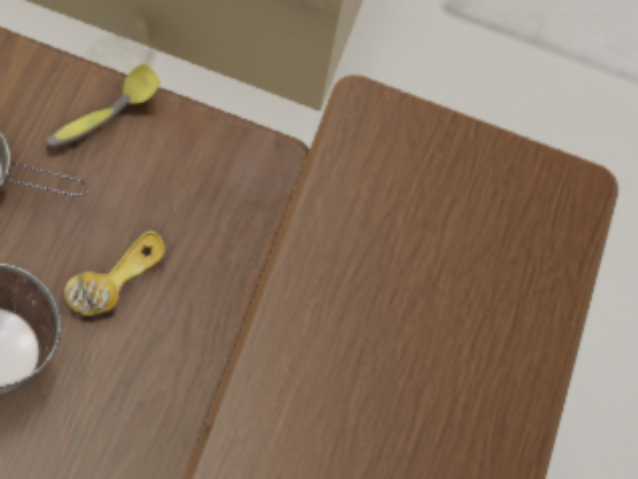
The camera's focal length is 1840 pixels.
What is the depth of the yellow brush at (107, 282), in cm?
167.3
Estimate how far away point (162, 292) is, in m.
1.620
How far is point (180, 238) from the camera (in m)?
1.653
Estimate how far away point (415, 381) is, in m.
1.462
